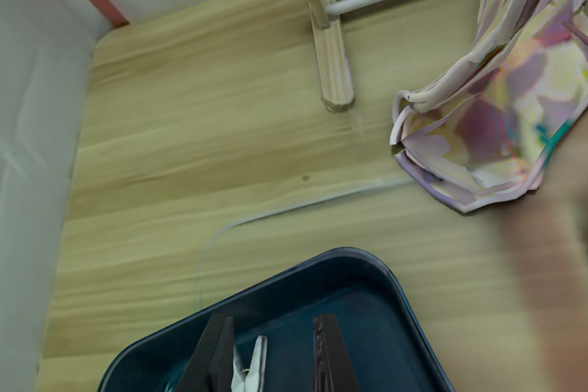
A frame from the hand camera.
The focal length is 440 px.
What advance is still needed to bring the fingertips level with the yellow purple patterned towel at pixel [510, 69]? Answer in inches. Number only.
7.1
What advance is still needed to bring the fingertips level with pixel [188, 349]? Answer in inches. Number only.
6.4
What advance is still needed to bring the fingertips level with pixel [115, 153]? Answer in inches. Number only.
12.5
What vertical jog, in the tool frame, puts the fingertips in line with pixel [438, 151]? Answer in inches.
up 3.1
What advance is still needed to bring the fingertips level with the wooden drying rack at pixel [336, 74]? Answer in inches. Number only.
9.5
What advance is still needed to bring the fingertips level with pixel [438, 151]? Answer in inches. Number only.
7.0
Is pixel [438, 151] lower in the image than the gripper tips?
no
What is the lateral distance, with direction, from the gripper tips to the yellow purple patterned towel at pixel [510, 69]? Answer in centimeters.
right 19.6
